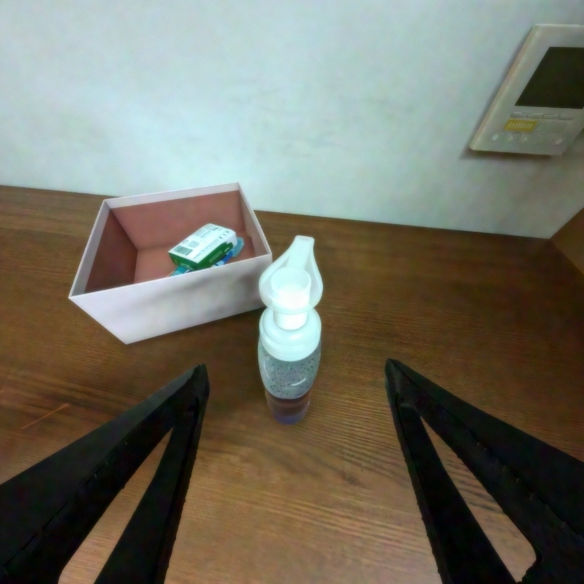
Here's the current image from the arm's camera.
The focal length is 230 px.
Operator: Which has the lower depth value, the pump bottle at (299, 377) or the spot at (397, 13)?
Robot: pump bottle at (299, 377)
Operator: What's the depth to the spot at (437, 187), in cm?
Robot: 39.4
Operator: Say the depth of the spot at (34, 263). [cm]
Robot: 36.6
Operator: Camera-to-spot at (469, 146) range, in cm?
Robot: 34.1
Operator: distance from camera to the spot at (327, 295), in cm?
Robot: 33.1
